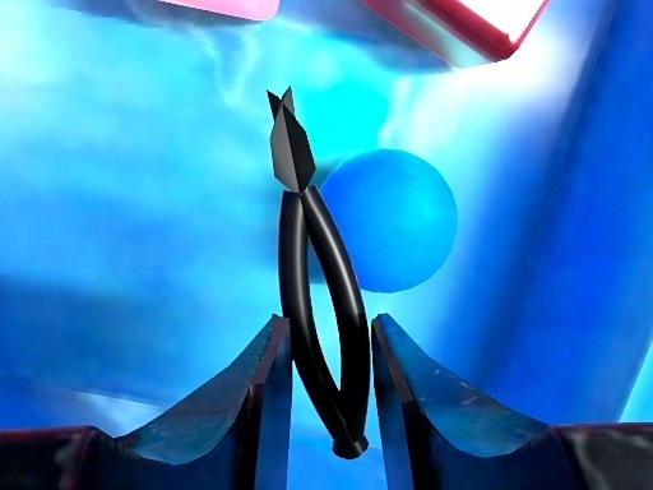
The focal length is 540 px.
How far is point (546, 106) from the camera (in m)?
0.23
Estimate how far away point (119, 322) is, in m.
0.24
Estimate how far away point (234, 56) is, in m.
0.22
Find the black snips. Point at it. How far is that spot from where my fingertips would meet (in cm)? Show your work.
Where the fingertips would meet: at (328, 311), depth ≈ 14.3 cm
Black snips: at (295, 235), depth ≈ 14.2 cm
Forward = object depth - fingertip depth = 14.2 - 14.3 = -0.1 cm
Right of the fingertips ≈ -0.9 cm
Down from the fingertips ≈ -2.0 cm
Total distance = √(forward² + right² + down²) = √((-0.1)² + (-0.9)² + (-2.0)²) = 2.2 cm
